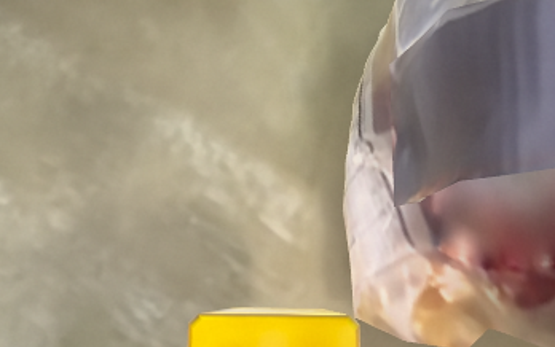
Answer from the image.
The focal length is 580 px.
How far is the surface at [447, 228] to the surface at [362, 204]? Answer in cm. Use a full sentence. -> The estimated distance from the surface at [362, 204] to the surface at [447, 228] is 4.1 centimetres.
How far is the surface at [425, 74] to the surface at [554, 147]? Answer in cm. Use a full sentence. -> The estimated distance from the surface at [554, 147] to the surface at [425, 74] is 5.3 centimetres.
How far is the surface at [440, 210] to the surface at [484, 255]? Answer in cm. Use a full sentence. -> The estimated distance from the surface at [484, 255] to the surface at [440, 210] is 2.2 centimetres.
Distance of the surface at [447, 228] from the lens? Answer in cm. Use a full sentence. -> The distance between the lens and the surface at [447, 228] is 22.5 centimetres.
